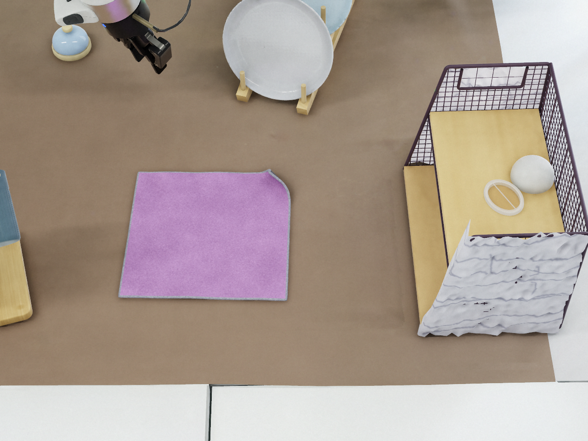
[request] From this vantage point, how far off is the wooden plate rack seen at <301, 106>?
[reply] 1.79 meters.
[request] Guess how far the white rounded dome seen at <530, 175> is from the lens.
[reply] 1.51 meters.
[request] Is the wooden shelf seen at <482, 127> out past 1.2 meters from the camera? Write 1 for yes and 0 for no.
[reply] 1
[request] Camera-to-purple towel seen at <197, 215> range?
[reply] 1.68 meters.
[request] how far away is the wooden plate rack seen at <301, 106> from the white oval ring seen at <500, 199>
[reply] 0.42 meters.
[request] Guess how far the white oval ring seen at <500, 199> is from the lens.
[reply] 1.51 meters.
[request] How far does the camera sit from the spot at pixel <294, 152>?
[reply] 1.75 meters.
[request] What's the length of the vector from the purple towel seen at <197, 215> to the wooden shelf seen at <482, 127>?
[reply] 0.45 meters.
